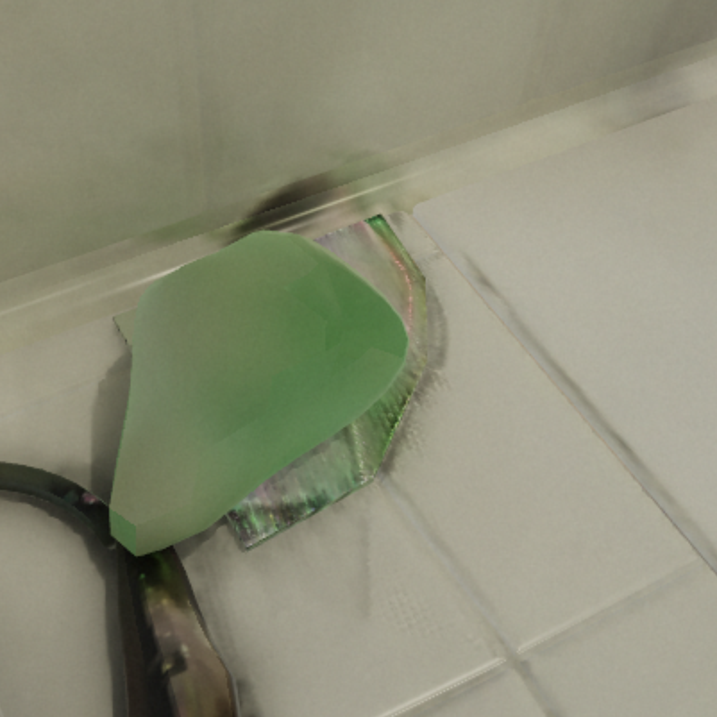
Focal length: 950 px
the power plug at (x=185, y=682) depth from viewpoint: 166 mm.
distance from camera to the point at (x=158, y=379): 193 mm.
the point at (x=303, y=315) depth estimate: 210 mm.
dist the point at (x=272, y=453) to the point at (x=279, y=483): 26 mm.
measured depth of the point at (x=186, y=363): 193 mm.
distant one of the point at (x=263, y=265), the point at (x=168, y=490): The point at (x=263, y=265).
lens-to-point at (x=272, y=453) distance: 200 mm.
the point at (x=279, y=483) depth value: 224 mm.
